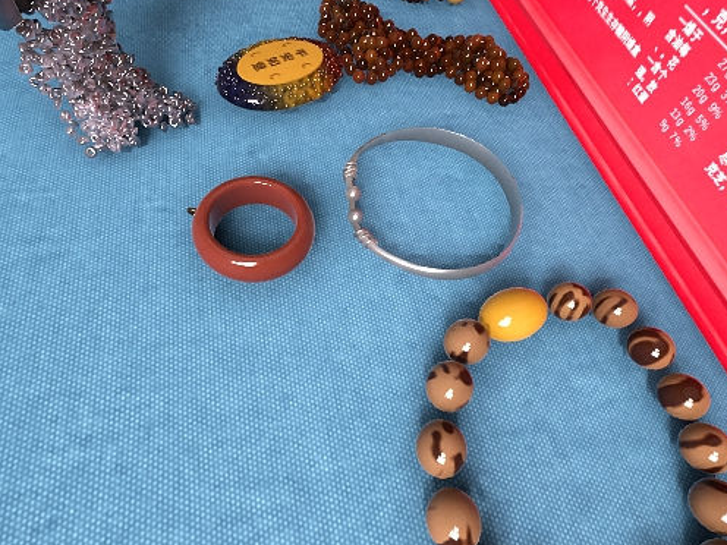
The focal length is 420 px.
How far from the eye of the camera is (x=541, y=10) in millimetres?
150

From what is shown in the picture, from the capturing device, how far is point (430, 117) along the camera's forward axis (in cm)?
13.6

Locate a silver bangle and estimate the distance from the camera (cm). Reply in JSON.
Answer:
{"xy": [490, 160], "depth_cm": 12.5}

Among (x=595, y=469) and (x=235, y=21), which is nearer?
(x=595, y=469)

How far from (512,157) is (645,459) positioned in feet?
0.293

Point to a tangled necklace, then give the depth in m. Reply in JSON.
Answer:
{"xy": [90, 82], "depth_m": 0.100}

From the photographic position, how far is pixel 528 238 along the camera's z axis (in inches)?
4.64

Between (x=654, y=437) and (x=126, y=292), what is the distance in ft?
0.408

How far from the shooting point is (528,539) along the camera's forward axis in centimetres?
8.2

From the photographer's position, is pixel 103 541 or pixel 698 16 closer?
pixel 103 541

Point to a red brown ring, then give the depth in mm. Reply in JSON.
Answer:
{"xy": [283, 260], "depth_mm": 93}

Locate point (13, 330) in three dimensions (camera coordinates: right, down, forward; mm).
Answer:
(-72, 12, 85)

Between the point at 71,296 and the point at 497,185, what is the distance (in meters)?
0.115

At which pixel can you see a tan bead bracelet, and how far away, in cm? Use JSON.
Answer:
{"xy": [444, 384], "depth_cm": 8.4}

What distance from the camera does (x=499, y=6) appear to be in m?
0.170

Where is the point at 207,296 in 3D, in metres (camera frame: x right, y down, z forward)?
(-0.036, 0.006, 0.095)

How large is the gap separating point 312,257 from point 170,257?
0.110ft

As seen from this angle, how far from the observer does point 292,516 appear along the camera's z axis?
7.8 centimetres

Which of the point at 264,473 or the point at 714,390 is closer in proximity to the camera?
the point at 264,473

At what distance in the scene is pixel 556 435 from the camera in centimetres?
9.2

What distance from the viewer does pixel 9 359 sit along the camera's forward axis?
0.083 meters
